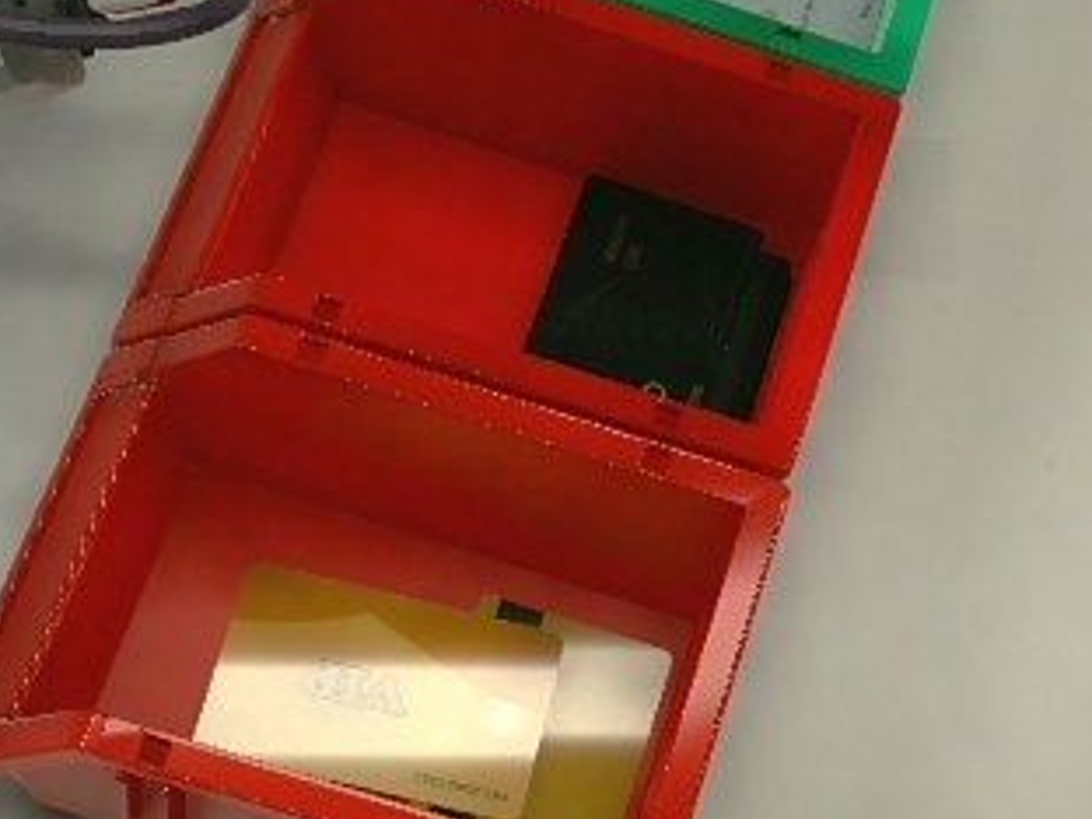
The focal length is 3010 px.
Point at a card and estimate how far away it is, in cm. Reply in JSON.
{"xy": [383, 712], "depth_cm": 78.4}
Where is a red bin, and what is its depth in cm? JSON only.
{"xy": [663, 533], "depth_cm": 77.5}
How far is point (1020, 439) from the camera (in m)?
0.870
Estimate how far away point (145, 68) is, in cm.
86.0
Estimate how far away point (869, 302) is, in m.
0.879
